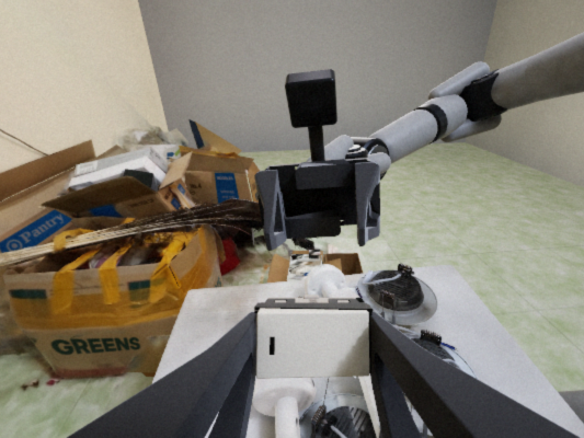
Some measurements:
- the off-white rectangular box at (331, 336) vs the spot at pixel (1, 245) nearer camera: the off-white rectangular box at (331, 336)
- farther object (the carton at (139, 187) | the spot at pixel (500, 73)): the carton at (139, 187)
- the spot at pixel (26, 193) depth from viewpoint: 1252 mm
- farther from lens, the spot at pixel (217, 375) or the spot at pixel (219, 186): the spot at pixel (219, 186)
